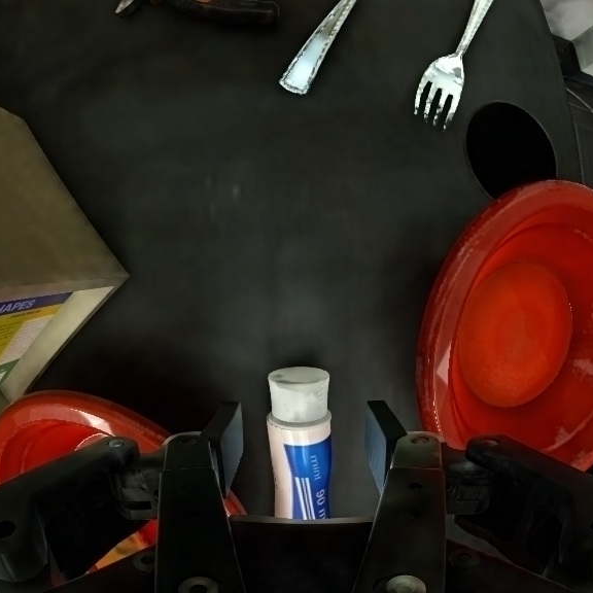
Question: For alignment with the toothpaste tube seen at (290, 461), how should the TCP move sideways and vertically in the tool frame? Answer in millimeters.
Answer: Correction is 7 millimeters left and 29 millimeters down.

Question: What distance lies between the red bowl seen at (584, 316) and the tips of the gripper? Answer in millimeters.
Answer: About 198 millimeters straight-line.

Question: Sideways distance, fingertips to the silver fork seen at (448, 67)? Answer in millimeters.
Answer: Just about 88 millimeters right.

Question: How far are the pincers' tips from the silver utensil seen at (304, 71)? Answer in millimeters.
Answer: That's about 180 millimeters.

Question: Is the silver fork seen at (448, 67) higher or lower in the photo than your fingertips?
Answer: The silver fork seen at (448, 67) is higher in the photo.

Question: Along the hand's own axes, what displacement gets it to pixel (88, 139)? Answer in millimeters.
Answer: 130 millimeters left, 144 millimeters up and 43 millimeters forward, gripper frame.

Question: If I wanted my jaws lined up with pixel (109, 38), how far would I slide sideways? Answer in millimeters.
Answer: Roughly 128 millimeters left.

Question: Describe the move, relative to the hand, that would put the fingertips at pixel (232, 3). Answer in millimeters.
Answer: You'd move 42 millimeters left, 218 millimeters up and 26 millimeters forward.

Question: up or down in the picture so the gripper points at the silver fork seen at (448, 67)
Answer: Looks like up.

